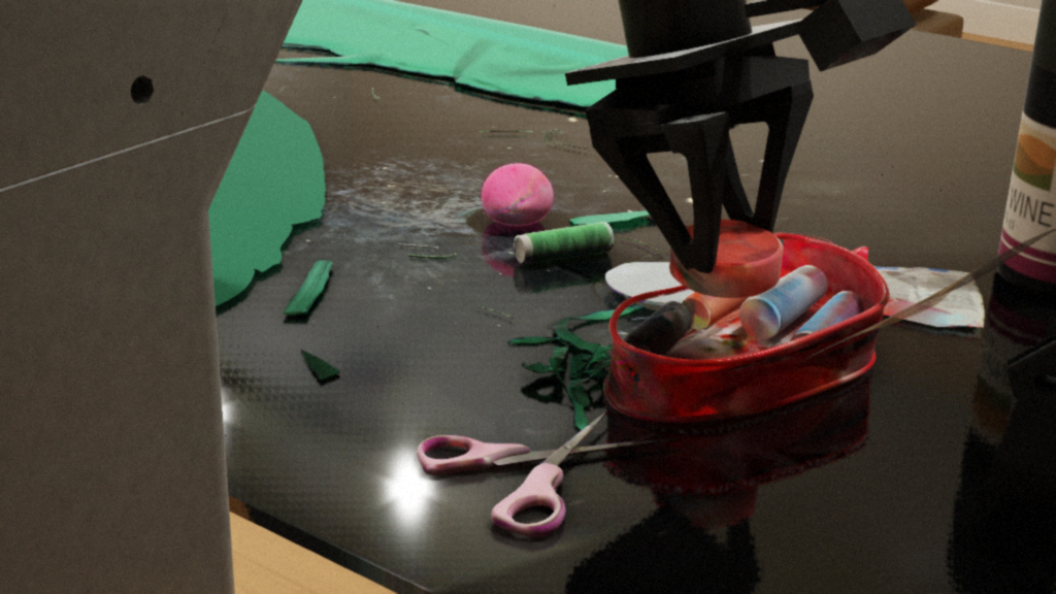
Give me the width of the pink ball, please.
4.5 centimeters wide.

